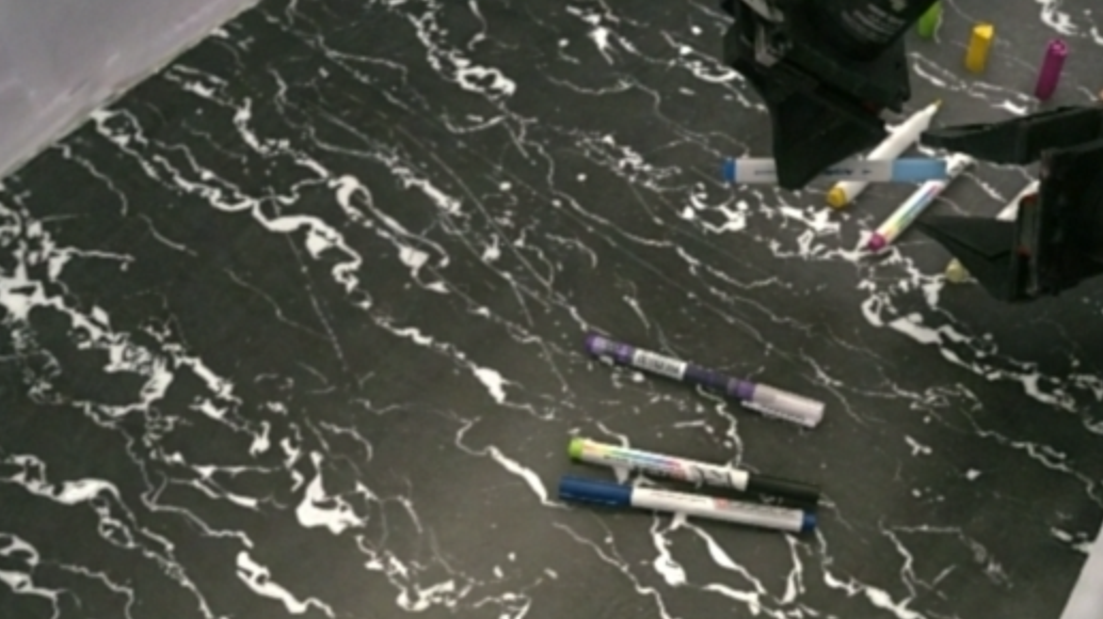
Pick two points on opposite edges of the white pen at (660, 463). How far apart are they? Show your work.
Actual size ≈ 10.0 cm
Edges: (570, 447), (746, 480)
Size in pixels = √((746 − 570)² + (480 − 447)²) = 179 px
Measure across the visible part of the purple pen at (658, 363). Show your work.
Actual size ≈ 10.2 cm
Edges: (587, 342), (753, 392)
Size in pixels = √((753 − 587)² + (392 − 342)²) = 173 px
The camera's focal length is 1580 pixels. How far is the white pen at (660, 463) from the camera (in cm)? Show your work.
Depth = focal length × actual size / size in pixels = 1580 × 10.0 / 179 = 88.3 cm
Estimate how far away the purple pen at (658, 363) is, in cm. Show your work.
Depth = focal length × actual size / size in pixels = 1580 × 10.2 / 173 = 93.2 cm
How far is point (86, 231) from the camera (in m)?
1.004
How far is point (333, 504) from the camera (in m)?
0.885
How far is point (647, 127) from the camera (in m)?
1.034
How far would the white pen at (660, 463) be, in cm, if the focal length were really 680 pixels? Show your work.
Depth = focal length × actual size / size in pixels = 680 × 10.0 / 179 = 38.0 cm
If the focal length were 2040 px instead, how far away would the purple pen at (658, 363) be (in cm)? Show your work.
Depth = focal length × actual size / size in pixels = 2040 × 10.2 / 173 = 120.3 cm
